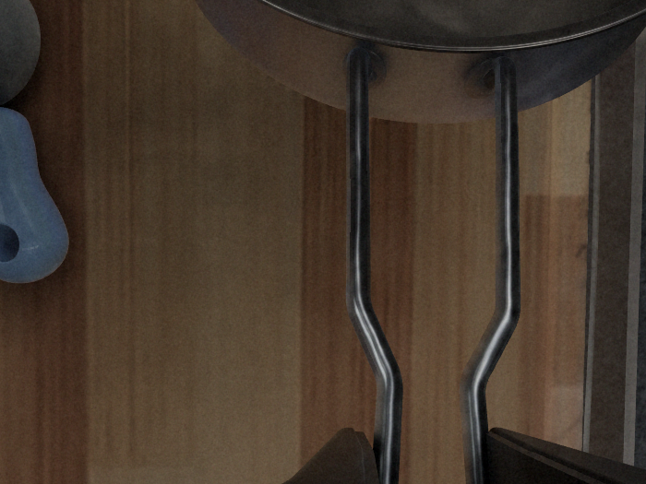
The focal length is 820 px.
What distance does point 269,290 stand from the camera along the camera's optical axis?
23.0 centimetres

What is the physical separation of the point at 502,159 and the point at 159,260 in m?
0.142

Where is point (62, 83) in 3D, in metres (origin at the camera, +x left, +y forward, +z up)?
(0.071, 0.225, 0.043)

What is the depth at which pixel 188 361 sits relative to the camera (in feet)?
0.757

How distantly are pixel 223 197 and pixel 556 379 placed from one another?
0.106 m

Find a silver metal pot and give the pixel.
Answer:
(371, 30)

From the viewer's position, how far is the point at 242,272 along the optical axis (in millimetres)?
229

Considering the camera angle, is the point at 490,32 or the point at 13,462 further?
the point at 13,462

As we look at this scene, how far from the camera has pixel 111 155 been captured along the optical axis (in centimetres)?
22.6

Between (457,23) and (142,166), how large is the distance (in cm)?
11.2

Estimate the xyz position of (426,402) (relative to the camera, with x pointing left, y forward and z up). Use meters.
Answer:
(-0.029, 0.233, -0.045)

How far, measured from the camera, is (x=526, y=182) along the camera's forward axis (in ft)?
0.749

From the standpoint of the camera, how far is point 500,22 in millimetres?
143

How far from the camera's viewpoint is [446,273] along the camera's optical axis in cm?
23.0

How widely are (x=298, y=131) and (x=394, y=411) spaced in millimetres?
144

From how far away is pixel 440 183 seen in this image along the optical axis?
0.748 feet

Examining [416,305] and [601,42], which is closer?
[601,42]

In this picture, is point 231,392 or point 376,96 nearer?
point 376,96
